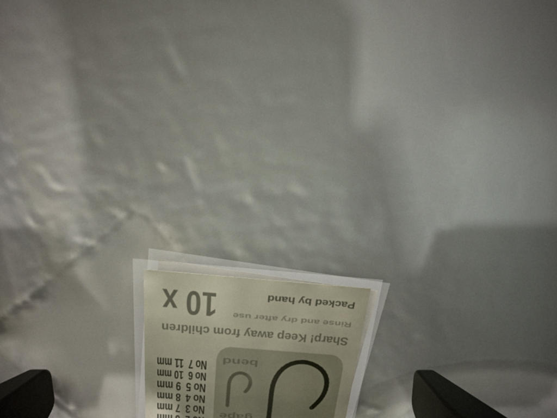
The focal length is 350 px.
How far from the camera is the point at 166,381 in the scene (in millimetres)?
108

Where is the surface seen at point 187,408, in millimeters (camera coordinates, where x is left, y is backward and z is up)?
(29, -111, -63)

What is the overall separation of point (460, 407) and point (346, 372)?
0.045 m

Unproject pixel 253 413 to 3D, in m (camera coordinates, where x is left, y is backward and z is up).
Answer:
(0.008, -0.112, -0.065)

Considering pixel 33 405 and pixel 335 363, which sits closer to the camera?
pixel 33 405

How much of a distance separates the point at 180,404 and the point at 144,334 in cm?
2.7

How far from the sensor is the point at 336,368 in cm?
10.7

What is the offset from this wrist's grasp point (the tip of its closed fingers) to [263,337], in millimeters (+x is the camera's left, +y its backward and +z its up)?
(-7, -19, 6)

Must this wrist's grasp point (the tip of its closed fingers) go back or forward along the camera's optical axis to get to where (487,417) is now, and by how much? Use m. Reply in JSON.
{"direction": "back", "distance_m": 0.021}

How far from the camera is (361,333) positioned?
104mm

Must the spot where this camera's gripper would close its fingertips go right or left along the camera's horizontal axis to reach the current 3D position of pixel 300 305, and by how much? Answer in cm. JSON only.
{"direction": "right", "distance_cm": 1.7}

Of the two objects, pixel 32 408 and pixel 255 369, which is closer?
pixel 32 408

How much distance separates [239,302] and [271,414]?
0.041 metres

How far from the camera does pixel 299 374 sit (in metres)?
0.108

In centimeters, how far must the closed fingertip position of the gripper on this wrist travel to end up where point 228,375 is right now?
2.5

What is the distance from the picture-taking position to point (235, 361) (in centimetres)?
10.6

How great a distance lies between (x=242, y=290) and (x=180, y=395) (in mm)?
42

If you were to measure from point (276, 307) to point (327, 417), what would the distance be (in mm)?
43

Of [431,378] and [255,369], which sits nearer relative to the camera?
[431,378]

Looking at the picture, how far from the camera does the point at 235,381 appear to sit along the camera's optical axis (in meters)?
0.108

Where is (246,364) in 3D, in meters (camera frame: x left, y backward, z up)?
(0.010, -0.106, -0.047)

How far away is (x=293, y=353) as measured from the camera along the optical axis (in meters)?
0.106

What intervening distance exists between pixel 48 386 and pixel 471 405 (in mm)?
92

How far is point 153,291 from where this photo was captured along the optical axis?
9.9 cm

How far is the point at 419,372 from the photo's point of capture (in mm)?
80
